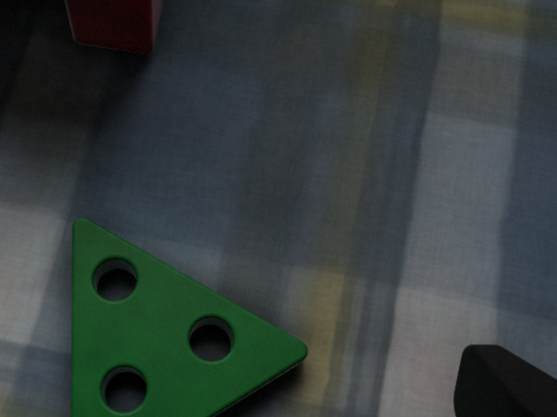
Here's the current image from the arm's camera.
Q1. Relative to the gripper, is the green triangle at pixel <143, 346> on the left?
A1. yes

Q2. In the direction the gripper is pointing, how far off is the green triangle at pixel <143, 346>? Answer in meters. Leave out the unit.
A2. 0.036

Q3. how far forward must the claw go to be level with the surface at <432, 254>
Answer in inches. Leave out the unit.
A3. 2.2

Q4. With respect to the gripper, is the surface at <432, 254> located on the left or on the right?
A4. right

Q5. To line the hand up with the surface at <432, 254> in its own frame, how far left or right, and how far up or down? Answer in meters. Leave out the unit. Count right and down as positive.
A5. (0.049, 0.011)

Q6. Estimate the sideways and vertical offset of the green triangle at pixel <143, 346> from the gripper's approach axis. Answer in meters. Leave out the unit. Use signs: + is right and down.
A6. (-0.010, 0.020)

